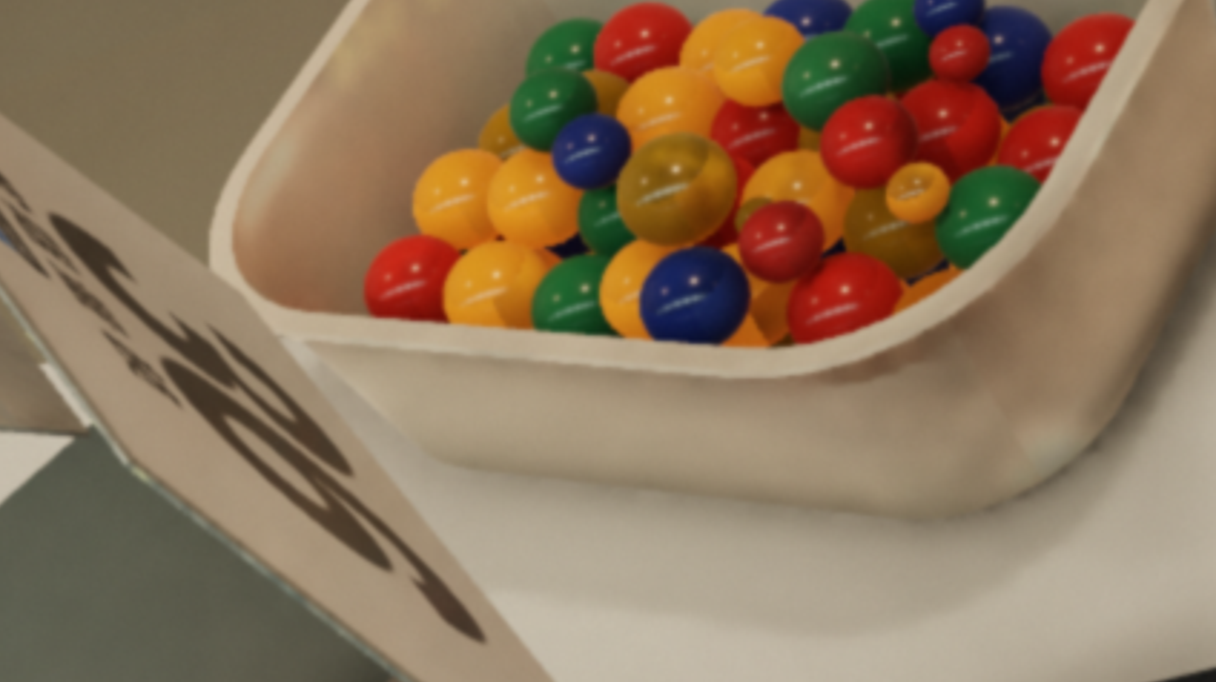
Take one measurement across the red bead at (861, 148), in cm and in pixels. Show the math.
Real size ~ 1.6 cm
Endpoints: (833, 177), (904, 106)
Size in the image = sqrt((904 - 833)**2 + (177 - 106)**2) = 100 px
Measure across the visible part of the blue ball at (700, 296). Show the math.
Real size ~ 1.7 cm
Endpoints: (640, 296), (750, 296)
Size in the image = 750 - 640 = 110 px
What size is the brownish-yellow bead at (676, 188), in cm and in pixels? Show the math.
Real size ~ 1.9 cm
Endpoints: (633, 232), (719, 146)
Size in the image = sqrt((719 - 633)**2 + (232 - 146)**2) = 122 px
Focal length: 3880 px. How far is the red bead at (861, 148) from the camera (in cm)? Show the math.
Distance = focal length * real size / size in the image = 3880 * 1.6 / 100 = 62.1 cm
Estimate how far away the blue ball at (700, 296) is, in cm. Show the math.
Distance = focal length * real size / size in the image = 3880 * 1.7 / 110 = 60.0 cm
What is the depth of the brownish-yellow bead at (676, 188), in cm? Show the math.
Distance = focal length * real size / size in the image = 3880 * 1.9 / 122 = 60.4 cm
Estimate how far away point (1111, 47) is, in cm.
61.0
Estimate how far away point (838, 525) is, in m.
0.610
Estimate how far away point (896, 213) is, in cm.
59.6
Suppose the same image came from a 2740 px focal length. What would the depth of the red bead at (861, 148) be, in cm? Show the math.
Distance = focal length * real size / size in the image = 2740 * 1.6 / 100 = 43.8 cm
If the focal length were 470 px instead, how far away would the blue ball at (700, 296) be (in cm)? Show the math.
Distance = focal length * real size / size in the image = 470 * 1.7 / 110 = 7.3 cm
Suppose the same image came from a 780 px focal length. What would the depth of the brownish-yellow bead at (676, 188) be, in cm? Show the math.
Distance = focal length * real size / size in the image = 780 * 1.9 / 122 = 12.1 cm
